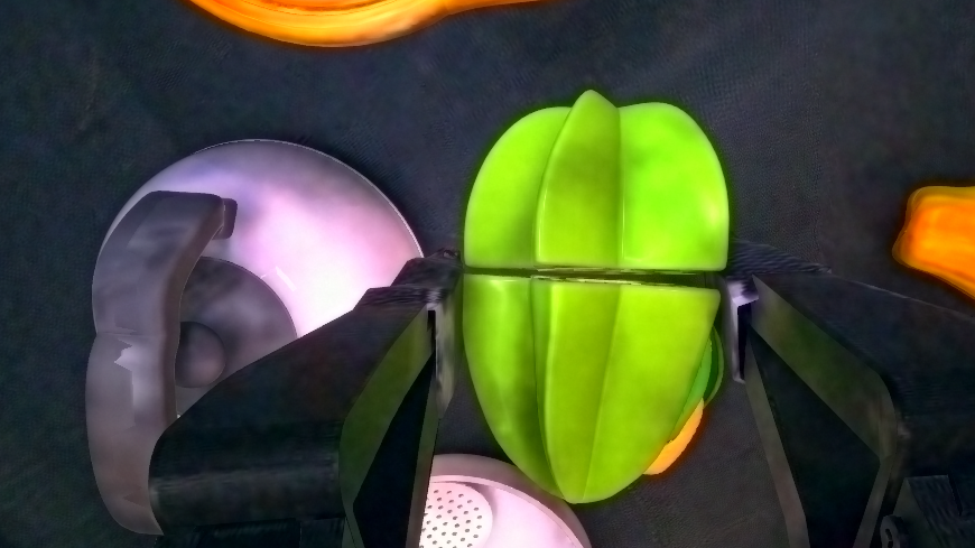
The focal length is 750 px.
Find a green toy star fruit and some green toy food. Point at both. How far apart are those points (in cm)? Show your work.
Green toy star fruit: at (553, 160), depth ~ 12.0 cm
Green toy food: at (625, 356), depth ~ 13.6 cm
Offset across the image ~ 3.4 cm
Depth offset = 13.6 - 12.0 = 1.6 cm
Distance = sqrt(offset across the image**2 + depth offset**2) = sqrt(3.4**2 + 1.6**2) = 3.8 cm
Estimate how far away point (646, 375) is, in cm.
13.7
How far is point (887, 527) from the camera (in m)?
0.083
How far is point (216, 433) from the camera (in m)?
0.080
